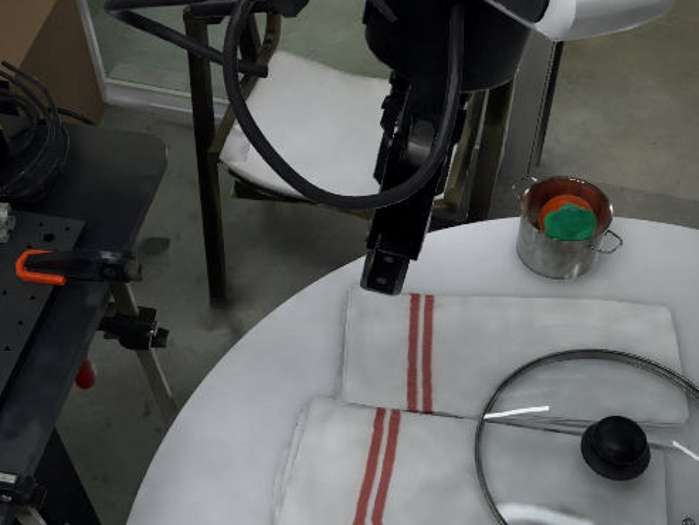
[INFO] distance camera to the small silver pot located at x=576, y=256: 99 centimeters
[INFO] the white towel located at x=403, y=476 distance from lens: 87 centimeters
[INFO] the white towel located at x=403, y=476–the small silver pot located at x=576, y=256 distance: 30 centimeters
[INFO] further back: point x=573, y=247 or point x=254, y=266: Point x=254, y=266
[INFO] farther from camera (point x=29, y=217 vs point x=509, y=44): Point x=29, y=217
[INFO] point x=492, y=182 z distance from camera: 162 centimeters
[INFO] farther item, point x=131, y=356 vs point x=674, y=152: Point x=674, y=152
